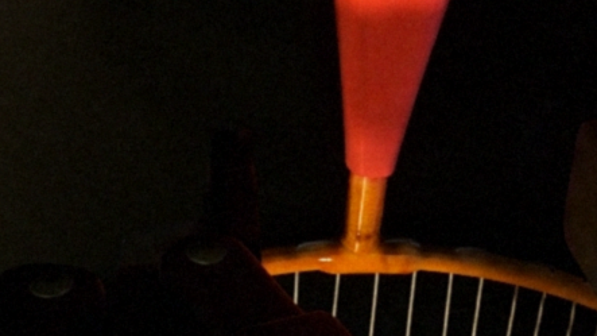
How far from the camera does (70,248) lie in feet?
0.864

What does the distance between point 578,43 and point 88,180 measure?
12.4 centimetres

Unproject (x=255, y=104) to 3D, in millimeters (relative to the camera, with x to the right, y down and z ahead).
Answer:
(-11, -15, 252)

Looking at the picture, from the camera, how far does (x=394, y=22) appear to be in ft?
0.738

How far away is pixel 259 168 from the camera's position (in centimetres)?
26.0

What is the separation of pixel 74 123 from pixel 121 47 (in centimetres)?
2.3

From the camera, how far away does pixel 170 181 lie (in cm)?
25.8

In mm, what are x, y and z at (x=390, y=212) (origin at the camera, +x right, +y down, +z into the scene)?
(24, 12, 271)

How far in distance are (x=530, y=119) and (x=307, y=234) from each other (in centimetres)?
6.3

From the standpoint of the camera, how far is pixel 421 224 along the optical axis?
274 mm

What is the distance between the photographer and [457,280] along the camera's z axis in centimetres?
28.3

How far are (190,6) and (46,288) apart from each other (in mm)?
135

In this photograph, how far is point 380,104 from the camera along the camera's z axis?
23.6 centimetres

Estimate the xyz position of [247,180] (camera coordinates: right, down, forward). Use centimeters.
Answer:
(-0.7, 0.2, 14.5)

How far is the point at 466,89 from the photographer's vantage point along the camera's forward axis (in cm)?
25.8

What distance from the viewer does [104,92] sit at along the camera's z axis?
0.246 metres
